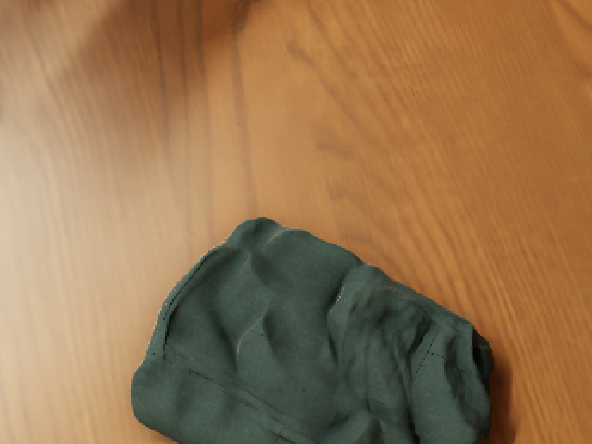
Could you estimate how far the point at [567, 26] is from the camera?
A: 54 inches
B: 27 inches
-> B: 27 inches
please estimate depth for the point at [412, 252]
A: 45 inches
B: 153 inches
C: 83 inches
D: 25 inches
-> D: 25 inches
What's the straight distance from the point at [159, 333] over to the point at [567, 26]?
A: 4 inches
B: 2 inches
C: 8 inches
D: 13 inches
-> D: 13 inches
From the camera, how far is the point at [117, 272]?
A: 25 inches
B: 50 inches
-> A: 25 inches
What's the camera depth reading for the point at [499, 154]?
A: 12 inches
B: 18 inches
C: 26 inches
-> C: 26 inches
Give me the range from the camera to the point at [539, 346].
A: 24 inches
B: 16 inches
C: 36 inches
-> A: 24 inches
